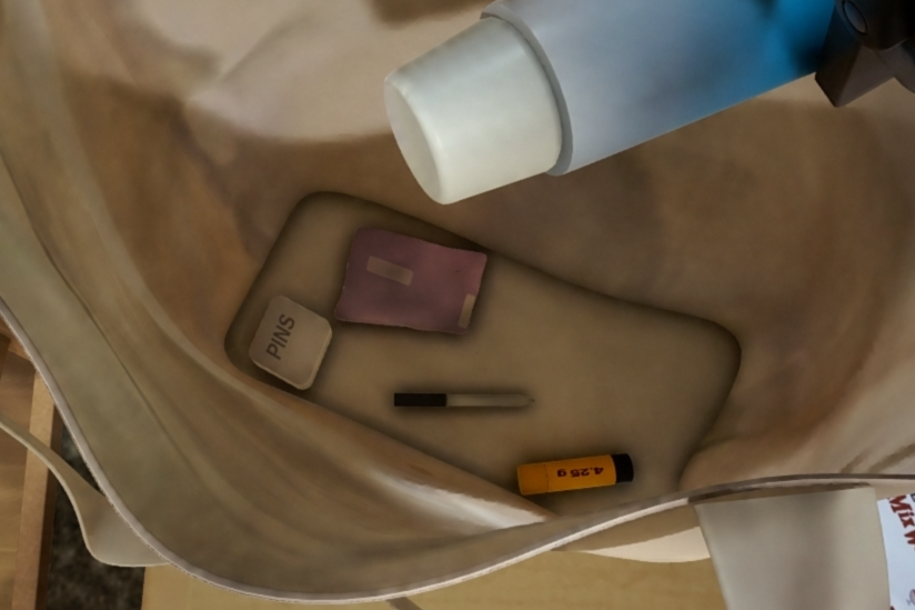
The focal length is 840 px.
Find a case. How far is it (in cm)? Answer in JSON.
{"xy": [292, 338], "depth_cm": 47.3}
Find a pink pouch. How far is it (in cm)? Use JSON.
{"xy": [399, 271], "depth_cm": 49.7}
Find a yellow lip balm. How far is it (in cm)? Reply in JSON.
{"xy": [591, 466], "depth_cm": 45.7}
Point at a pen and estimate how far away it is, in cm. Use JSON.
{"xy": [431, 399], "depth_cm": 47.6}
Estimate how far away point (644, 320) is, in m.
0.50
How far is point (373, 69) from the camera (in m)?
0.38
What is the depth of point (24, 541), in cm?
77.9
